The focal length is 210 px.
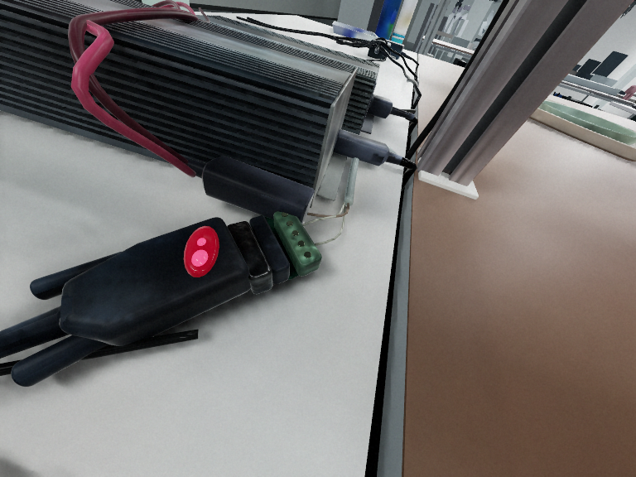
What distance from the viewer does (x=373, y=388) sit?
0.224 feet

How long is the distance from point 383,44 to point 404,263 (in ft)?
2.266

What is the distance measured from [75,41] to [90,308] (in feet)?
0.254

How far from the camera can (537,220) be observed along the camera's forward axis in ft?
0.523

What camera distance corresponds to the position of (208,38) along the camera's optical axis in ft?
0.354

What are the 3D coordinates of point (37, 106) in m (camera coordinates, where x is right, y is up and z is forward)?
(-0.151, 0.071, 0.112)

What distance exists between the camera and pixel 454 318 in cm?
8.9

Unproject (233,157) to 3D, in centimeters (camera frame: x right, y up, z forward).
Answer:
(-4.2, 4.0, 10.4)

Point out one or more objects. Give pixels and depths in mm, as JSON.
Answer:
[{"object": "serial adapter", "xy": [194, 257], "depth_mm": 65}, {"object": "cream white tray", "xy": [622, 153], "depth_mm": 355}]

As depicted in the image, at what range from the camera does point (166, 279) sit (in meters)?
0.061

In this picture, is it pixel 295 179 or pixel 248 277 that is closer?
pixel 248 277

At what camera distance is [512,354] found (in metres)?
0.084

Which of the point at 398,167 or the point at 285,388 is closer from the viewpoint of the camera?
the point at 285,388

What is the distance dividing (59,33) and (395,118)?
27.7 cm

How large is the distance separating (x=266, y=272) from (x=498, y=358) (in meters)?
0.096

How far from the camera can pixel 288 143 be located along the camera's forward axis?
0.092m

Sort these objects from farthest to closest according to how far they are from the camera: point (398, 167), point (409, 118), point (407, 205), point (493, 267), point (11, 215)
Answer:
point (409, 118) → point (398, 167) → point (407, 205) → point (493, 267) → point (11, 215)

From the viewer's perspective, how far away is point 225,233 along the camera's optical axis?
75mm
